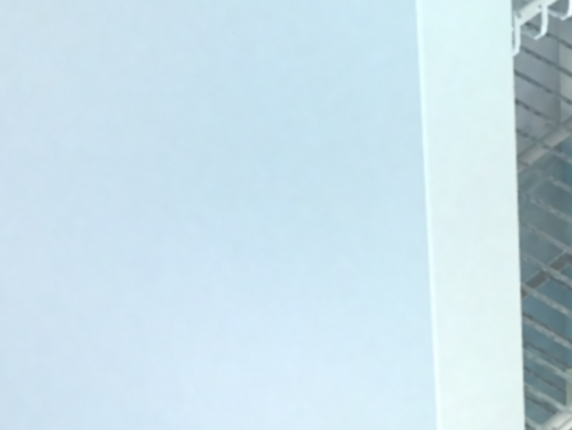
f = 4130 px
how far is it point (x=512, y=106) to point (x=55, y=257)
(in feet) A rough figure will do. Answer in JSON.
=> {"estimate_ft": 1}
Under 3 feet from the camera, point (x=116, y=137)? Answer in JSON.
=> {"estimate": false}
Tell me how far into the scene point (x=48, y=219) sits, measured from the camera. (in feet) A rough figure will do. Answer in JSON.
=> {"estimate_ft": 5}
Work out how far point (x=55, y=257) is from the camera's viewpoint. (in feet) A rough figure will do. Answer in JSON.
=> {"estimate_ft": 5}
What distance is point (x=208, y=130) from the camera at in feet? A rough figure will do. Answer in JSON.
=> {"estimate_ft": 5}
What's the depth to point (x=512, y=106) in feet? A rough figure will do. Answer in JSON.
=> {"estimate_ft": 5}
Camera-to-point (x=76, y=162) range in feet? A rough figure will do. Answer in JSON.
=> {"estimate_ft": 5}
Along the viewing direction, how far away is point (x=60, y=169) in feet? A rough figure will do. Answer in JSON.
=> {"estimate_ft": 5}
